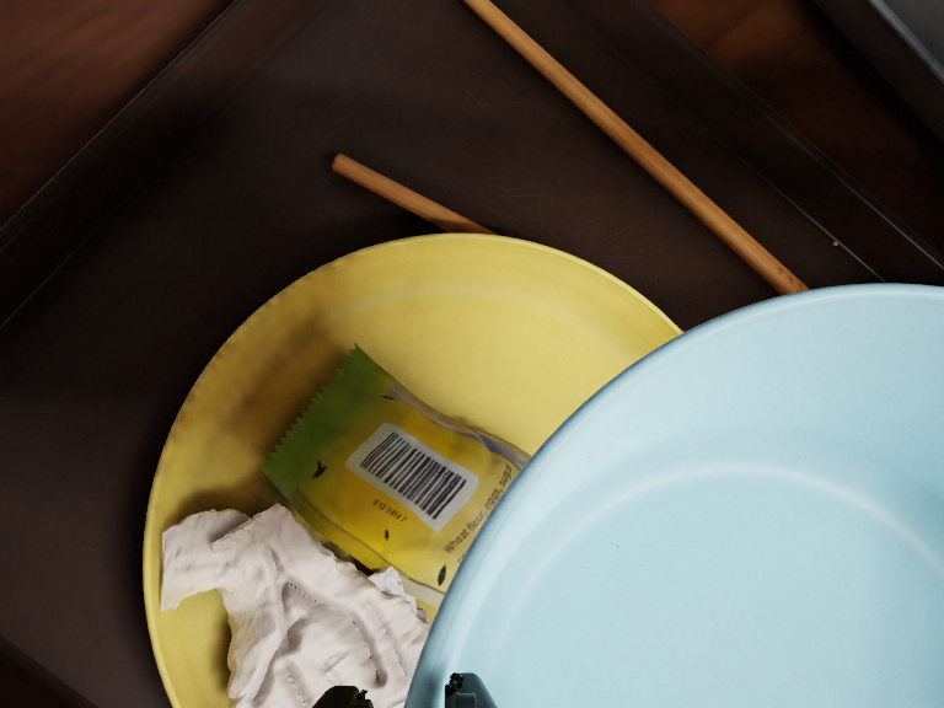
Lining the jaws up with the wooden chopstick near (408,203) requires a translation of 1.1cm to the left and 1.1cm up.
Seen from the camera, the wooden chopstick near (408,203) lies at a depth of 28.1cm.
